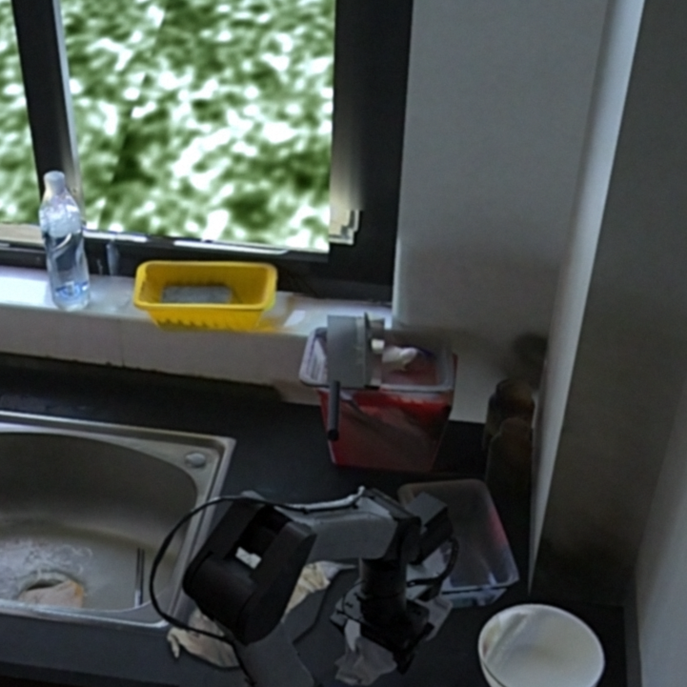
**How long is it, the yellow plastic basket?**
0.22 m

